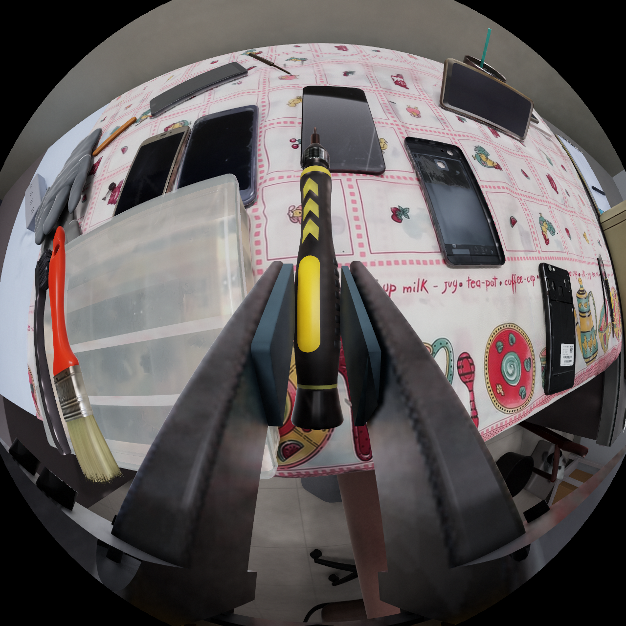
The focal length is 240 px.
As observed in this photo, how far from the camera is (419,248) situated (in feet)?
0.58

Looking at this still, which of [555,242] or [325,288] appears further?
[555,242]

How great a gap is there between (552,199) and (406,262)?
0.32 meters

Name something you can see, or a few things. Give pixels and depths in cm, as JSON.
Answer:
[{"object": "paint brush", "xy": [68, 368], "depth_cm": 9.6}, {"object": "leaning phone", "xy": [457, 88], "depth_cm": 17.6}, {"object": "black phone back cover", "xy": [444, 188], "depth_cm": 18.5}]

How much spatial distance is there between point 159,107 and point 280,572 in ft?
6.28

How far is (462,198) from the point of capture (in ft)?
0.60

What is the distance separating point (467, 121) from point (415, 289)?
11.61 inches

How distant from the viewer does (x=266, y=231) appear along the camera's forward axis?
0.17 meters

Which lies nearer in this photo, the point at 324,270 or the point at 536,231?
the point at 324,270

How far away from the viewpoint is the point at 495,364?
0.537 ft

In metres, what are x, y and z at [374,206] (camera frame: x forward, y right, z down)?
(0.179, 0.051, -0.088)

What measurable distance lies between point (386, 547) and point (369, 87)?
39.3 centimetres

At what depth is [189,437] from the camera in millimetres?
19

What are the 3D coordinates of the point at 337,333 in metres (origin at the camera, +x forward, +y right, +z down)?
(0.075, 0.008, 0.006)

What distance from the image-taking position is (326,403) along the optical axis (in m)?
0.07

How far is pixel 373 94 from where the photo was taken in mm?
208

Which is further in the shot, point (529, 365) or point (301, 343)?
point (529, 365)

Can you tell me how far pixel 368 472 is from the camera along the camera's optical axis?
613 millimetres
